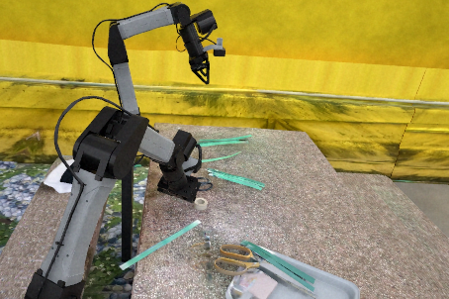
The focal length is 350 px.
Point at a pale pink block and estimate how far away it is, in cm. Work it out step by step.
Pixel: (255, 286)
Edges: (243, 274), (270, 294)
Size in pixels = √((270 − 243)² + (294 − 274)²) = 34 px
Physical size ≈ 7.8 cm
Distance from the camera = focal length × physical size / size in pixels = 350 × 7.8 / 34 = 80.3 cm
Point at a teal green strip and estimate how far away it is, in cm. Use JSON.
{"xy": [174, 236], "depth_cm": 97.1}
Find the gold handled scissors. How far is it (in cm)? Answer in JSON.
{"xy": [281, 272], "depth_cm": 85.7}
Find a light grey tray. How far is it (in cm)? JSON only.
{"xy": [336, 284], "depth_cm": 86.6}
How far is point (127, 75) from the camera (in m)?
1.22
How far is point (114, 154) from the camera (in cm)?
59.6
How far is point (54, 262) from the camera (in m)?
0.60
